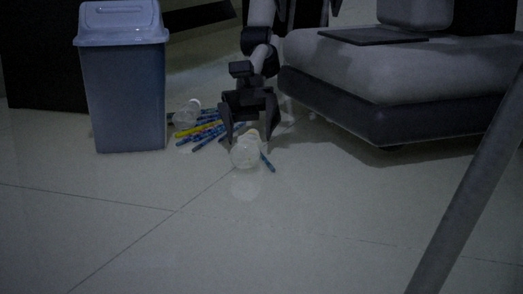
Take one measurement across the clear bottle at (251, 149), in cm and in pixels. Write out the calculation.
Actual size ≈ 4.4 cm
Edge pixels: (236, 145), (260, 152)
Apparent size = √((260 − 236)² + (152 − 145)²) = 25 px
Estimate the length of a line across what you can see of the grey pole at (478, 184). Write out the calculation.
Actual size ≈ 2.1 cm
Edge pixels: (463, 177), (493, 192)
Apparent size = √((493 − 463)² + (192 − 177)²) = 34 px
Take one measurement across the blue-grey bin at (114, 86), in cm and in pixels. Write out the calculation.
Actual size ≈ 15.2 cm
Edge pixels: (83, 76), (165, 76)
Apparent size = 165 − 83 = 82 px
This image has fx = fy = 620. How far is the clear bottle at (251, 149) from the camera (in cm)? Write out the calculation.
Distance from the camera = focal length × actual size ÷ apparent size = 620 × 4.4 ÷ 25 = 109.1 cm
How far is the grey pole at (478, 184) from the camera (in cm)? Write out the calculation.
Distance from the camera = focal length × actual size ÷ apparent size = 620 × 2.1 ÷ 34 = 38.3 cm
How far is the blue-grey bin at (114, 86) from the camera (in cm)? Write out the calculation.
Distance from the camera = focal length × actual size ÷ apparent size = 620 × 15.2 ÷ 82 = 114.9 cm
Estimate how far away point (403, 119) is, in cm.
104.8
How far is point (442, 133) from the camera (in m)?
1.083
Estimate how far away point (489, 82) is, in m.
1.093
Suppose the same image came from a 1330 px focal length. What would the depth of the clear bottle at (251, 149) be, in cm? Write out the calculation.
Distance from the camera = focal length × actual size ÷ apparent size = 1330 × 4.4 ÷ 25 = 234.1 cm
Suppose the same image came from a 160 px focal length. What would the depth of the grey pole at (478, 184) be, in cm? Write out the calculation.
Distance from the camera = focal length × actual size ÷ apparent size = 160 × 2.1 ÷ 34 = 9.9 cm
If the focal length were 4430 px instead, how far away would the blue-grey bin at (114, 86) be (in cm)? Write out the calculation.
Distance from the camera = focal length × actual size ÷ apparent size = 4430 × 15.2 ÷ 82 = 821.2 cm
